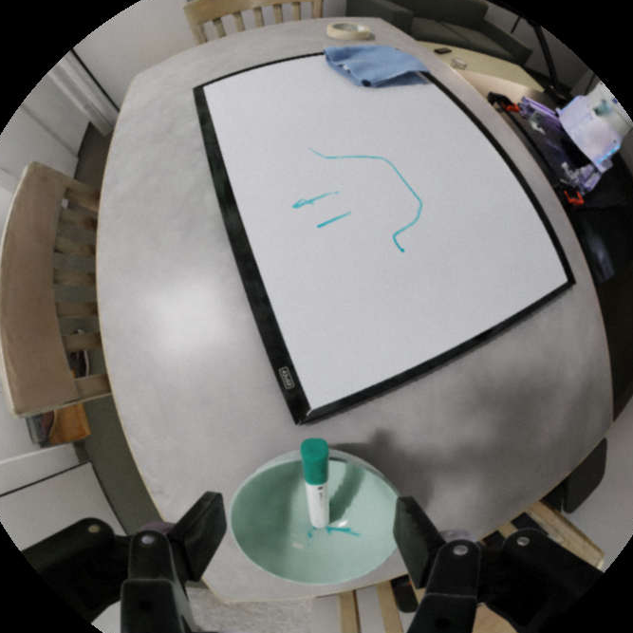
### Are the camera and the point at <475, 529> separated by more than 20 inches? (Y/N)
N.

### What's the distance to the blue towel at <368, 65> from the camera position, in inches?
11.4 inches.

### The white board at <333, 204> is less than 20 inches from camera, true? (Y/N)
Y.

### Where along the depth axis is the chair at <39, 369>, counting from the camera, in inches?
7.0 inches.

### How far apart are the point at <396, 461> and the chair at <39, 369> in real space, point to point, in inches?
17.2 inches.

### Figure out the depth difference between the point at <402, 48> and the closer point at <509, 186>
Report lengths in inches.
3.2 inches.

